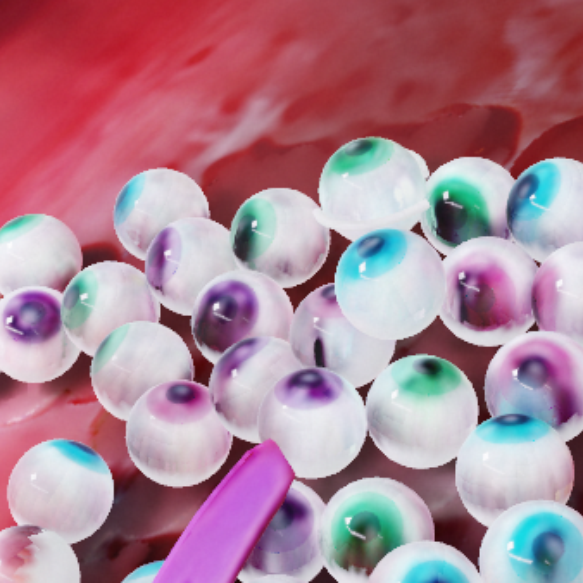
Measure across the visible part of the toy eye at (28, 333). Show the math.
True size: about 1.8 cm
Opposite edges: (15, 290), (43, 381)
Size in the image = sqrt((43 - 15)^2 + (381 - 290)^2) = 95 px
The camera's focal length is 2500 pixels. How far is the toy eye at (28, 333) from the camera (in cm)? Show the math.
Distance = focal length * true size / size in the image = 2500 * 1.8 / 95 = 47.4 cm
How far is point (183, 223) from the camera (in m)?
0.47
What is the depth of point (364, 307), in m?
0.41
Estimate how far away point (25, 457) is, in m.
0.44
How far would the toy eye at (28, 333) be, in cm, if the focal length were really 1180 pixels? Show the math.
Distance = focal length * true size / size in the image = 1180 * 1.8 / 95 = 22.4 cm
